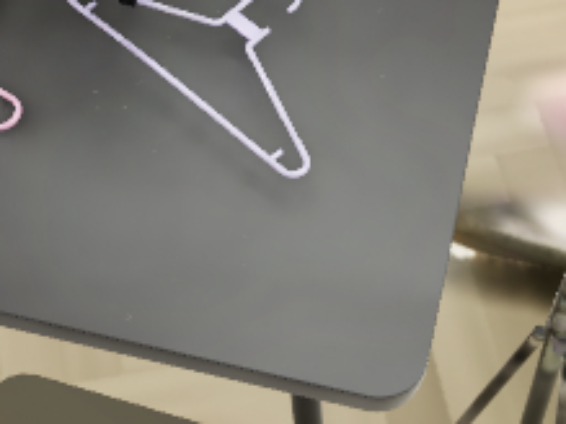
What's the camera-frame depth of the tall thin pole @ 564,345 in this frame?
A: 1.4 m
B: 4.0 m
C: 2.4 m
A: 1.4 m
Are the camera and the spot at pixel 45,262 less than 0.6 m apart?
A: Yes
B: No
B: No
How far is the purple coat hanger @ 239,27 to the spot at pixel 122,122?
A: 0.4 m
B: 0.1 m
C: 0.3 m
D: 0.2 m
D: 0.2 m
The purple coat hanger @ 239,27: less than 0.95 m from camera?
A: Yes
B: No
B: No
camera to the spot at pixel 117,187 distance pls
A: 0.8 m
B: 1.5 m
B: 1.5 m
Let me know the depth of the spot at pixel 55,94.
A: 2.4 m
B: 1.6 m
B: 1.6 m
